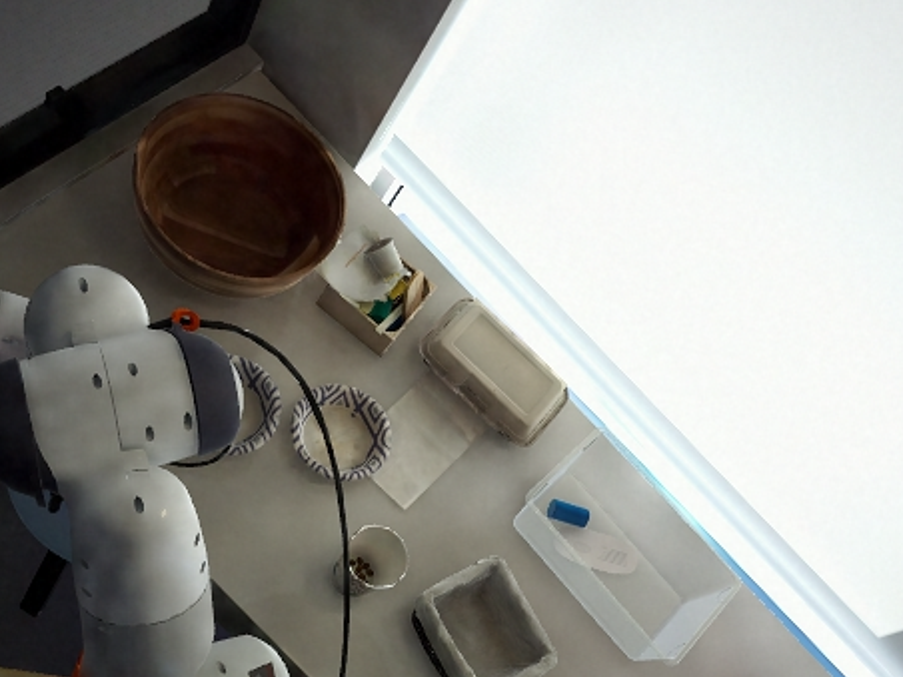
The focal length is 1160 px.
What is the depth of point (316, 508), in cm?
167.9
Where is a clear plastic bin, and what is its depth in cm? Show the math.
Position in the image: (638, 618)
Edge pixels: (553, 469), (700, 636)
Size in pixels = √((700 - 553)² + (636 - 469)²) = 222 px
True size ≈ 33.5 cm
Distance from the camera = focal length × true size / size in pixels = 1160 × 33.5 / 222 = 175.0 cm
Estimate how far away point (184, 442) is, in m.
0.97
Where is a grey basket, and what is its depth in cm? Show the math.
Position in the image: (498, 640)
Edge pixels: (433, 662), (531, 607)
Size in pixels = √((531 - 433)² + (662 - 607)²) = 112 px
True size ≈ 16.0 cm
Distance from the camera = focal length × true size / size in pixels = 1160 × 16.0 / 112 = 165.7 cm
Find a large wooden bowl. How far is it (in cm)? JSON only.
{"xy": [264, 206], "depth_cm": 178.4}
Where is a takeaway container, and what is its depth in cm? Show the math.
Position in the image: (464, 340)
Edge pixels: (439, 319), (549, 424)
Size in pixels = √((549 - 439)² + (424 - 319)²) = 152 px
True size ≈ 23.8 cm
Distance from the camera = focal length × true size / size in pixels = 1160 × 23.8 / 152 = 181.6 cm
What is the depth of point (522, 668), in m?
1.69
